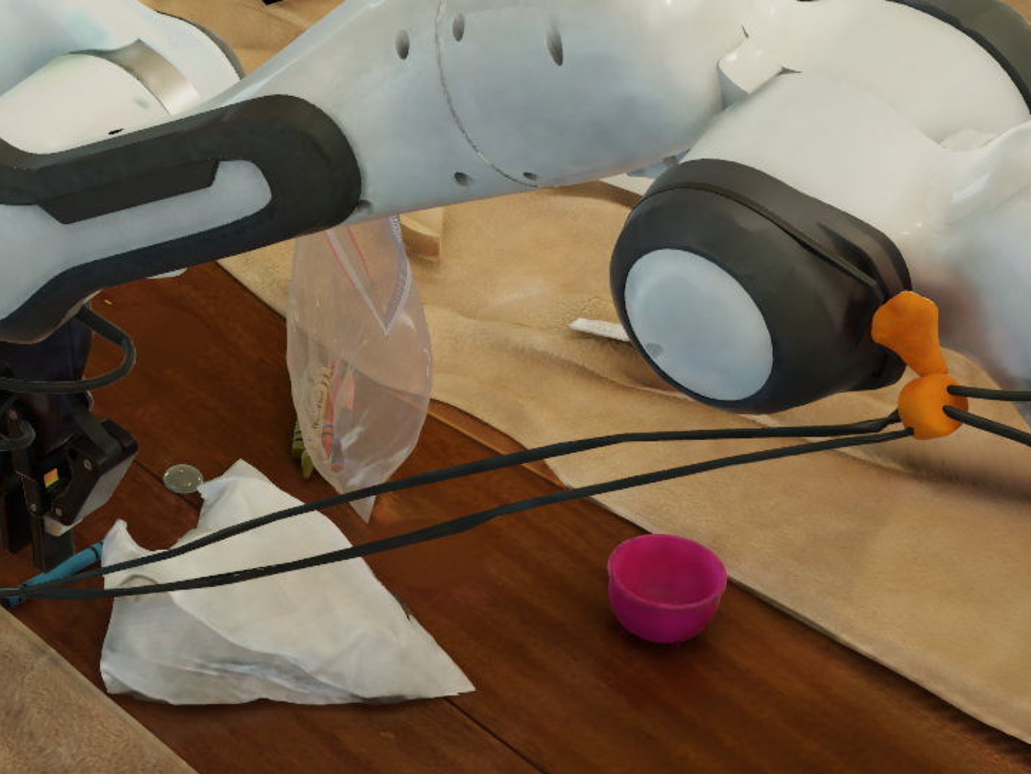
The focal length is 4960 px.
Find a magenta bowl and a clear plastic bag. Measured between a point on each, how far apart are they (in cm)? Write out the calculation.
Magenta bowl: at (657, 596), depth ≈ 249.5 cm
Clear plastic bag: at (363, 363), depth ≈ 248.9 cm
Gap across the image ≈ 18.9 cm
Depth gap = 249.5 - 248.9 = 0.6 cm
Total distance = √(gap across the image² + depth gap²) = √(18.9² + 0.6²) = 18.9 cm
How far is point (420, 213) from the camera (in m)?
2.707
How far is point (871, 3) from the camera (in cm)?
196.1
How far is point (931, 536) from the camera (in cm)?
254.4
